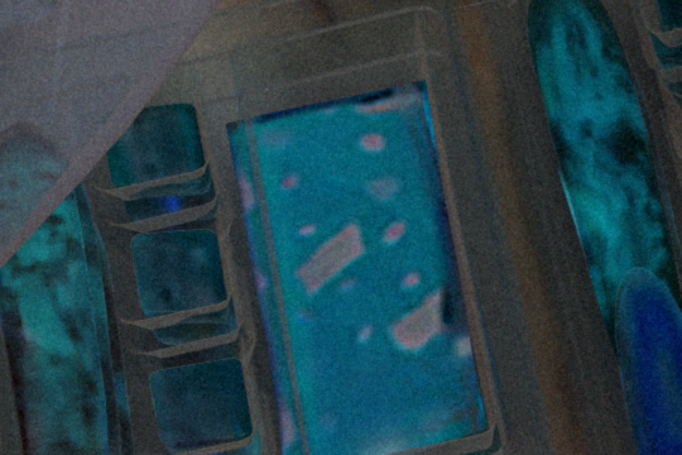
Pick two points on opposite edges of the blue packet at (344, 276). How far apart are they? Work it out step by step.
Real span ≈ 3.5 cm
Endpoints: (281, 288), (456, 257)
Span in pixels = sqrt((456 - 281)^2 + (288 - 257)^2) = 178 px
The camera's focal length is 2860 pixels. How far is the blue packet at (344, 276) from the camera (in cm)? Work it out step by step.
Distance = focal length * real span / span in pixels = 2860 * 3.5 / 178 = 56.2 cm
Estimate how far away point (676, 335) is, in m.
0.531
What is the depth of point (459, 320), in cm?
54.4
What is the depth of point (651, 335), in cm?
53.1
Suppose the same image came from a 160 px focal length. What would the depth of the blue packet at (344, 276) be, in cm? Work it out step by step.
Distance = focal length * real span / span in pixels = 160 * 3.5 / 178 = 3.1 cm
